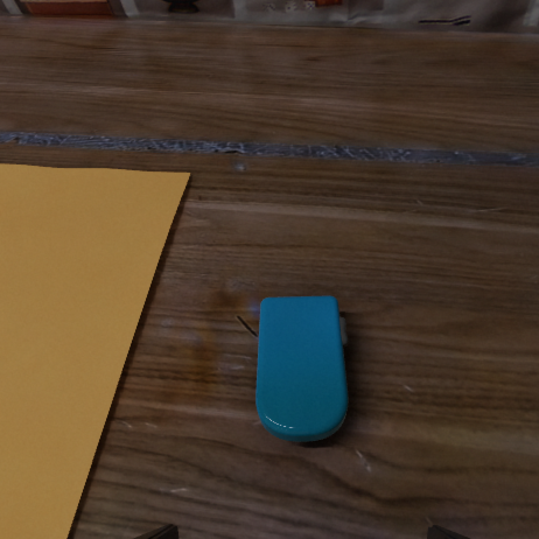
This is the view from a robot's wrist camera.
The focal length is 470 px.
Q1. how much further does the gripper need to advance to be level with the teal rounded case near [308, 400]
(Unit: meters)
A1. Roughly 0.116 m ahead of the tips.

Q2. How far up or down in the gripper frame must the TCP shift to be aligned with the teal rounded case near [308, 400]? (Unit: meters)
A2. The gripper should go 0.040 m down.

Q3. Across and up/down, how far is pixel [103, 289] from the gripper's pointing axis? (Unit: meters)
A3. The in-plane displacement from the gripper axis to pixel [103, 289] amounts to 0.147 m left and 0.018 m down.

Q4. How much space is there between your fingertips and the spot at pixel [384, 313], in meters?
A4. roughly 0.207 m

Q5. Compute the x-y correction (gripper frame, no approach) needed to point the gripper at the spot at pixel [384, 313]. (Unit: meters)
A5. Move the gripper 0.060 m right and 0.027 m down.

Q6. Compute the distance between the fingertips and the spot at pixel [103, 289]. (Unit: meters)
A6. Distance is 0.260 m.

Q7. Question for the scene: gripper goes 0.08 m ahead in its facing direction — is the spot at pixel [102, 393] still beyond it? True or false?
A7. true

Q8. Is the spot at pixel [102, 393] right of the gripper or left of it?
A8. Left, as far as I can tell.

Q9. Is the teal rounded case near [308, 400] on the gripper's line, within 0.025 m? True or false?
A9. false

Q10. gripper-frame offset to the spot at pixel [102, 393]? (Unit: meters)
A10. In the end effector's frame, the offset from the fingertips to the spot at pixel [102, 393] is 0.125 m left, 0.057 m down and 0.144 m forward.

